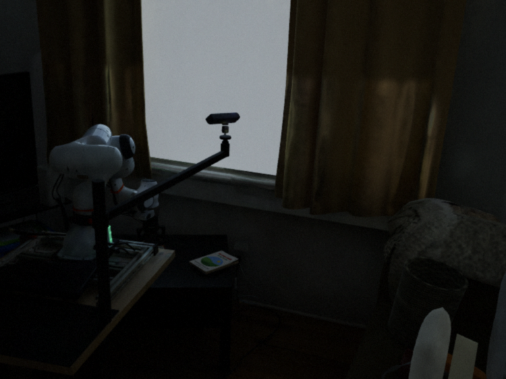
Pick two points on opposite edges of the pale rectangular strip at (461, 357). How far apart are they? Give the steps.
Actual span ≈ 6.5 cm
Edges: (452, 356), (474, 360)
Span in the image = sqrt((474 - 452)^2 + (360 - 356)^2) = 22 px
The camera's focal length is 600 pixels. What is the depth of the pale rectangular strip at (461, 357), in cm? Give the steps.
Distance = focal length * actual span / span in the image = 600 * 6.5 / 22 = 177.3 cm
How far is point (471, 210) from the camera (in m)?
2.50
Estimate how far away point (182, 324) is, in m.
2.76
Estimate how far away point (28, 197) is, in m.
3.28
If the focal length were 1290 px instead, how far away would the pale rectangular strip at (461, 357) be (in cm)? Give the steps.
Distance = focal length * actual span / span in the image = 1290 * 6.5 / 22 = 381.1 cm
